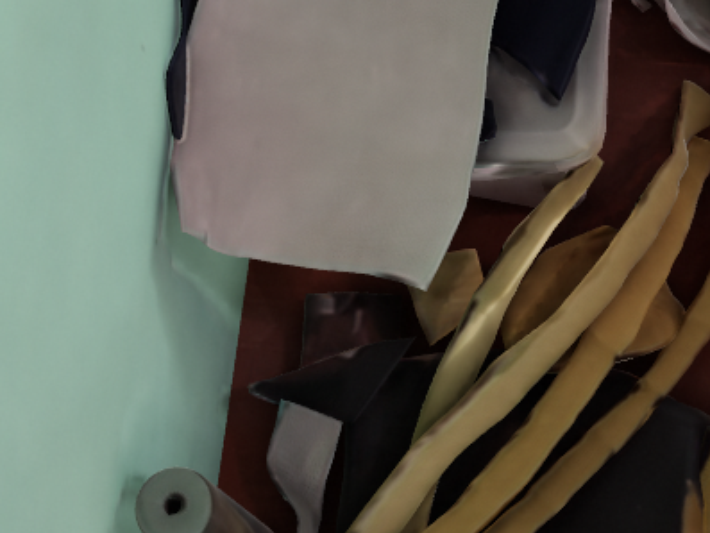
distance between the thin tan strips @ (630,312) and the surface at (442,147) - 13.1 cm.
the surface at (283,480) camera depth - 93.7 cm.
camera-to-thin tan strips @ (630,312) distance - 87.5 cm.
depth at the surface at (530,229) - 87.3 cm.
